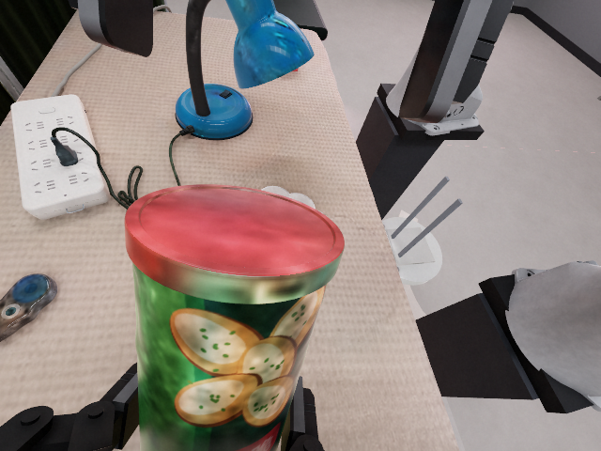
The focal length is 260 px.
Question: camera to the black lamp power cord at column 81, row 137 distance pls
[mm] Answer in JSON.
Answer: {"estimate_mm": 350}

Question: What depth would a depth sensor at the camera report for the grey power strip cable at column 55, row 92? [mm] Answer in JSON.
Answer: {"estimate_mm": 468}

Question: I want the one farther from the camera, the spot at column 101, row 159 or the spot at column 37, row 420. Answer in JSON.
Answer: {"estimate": "spot at column 101, row 159"}

